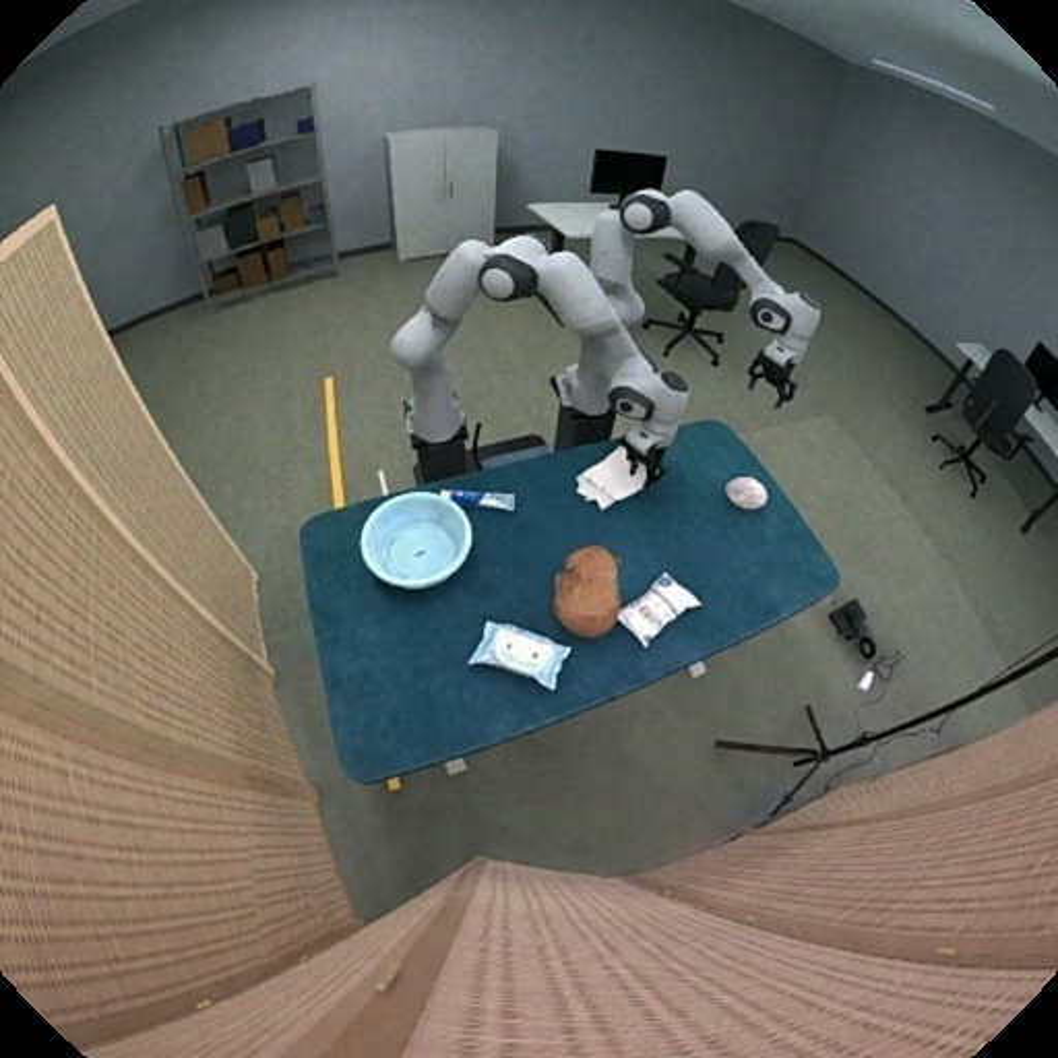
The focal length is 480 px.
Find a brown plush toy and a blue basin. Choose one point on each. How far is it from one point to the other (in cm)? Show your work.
Brown plush toy: pixel (594, 571), depth: about 95.4 cm
Blue basin: pixel (408, 527), depth: about 119.3 cm
Gap across the image: about 45.1 cm
Depth gap = 119.3 - 95.4 = 23.9 cm
Distance = sqrt(gap across the image^2 + depth gap^2) = sqrt(45.1^2 + 23.9^2) = 51.0 cm
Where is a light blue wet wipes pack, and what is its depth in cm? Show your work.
Location: (544, 651)
Edges: (481, 642), (559, 665)
Apparent size = sqrt((559 - 481)^2 + (665 - 642)^2) = 81 px
Real size: about 17.4 cm
Depth = focal length * real size / apparent size = 480 * 17.4 / 81 = 103.1 cm
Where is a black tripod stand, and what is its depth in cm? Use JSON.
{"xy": [1046, 658], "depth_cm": 53.5}
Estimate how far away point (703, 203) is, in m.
0.88
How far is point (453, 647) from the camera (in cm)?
102.2
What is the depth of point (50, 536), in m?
0.53
